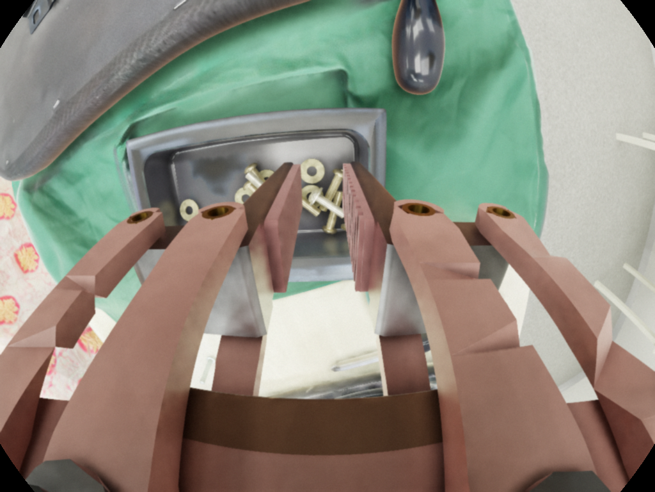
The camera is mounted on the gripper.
Relative to the camera, the gold washer at <314, 180> sits at a depth of eighteen centimetres.
Between the silver bolt at <326, 204> and pixel <411, 34>, the one lying at greater depth is the silver bolt at <326, 204>.
The segment joining pixel <142, 84> and pixel <383, 203> has a length of twenty-one centimetres.
The photo places the black-handled screwdriver at <373, 357> at a depth of twenty-five centimetres.
Measured point to point, the black screwdriver at <410, 41> and pixel <129, 37> are seventeen centimetres apart.
The camera sees the black screwdriver at <410, 41> at a depth of twelve centimetres.
Depth-wise, of pixel <273, 158> and pixel <383, 203>, the nearer is pixel <383, 203>.
distance from the black-handled screwdriver at <373, 357> to the gold washer at <314, 180> is roughly nineteen centimetres
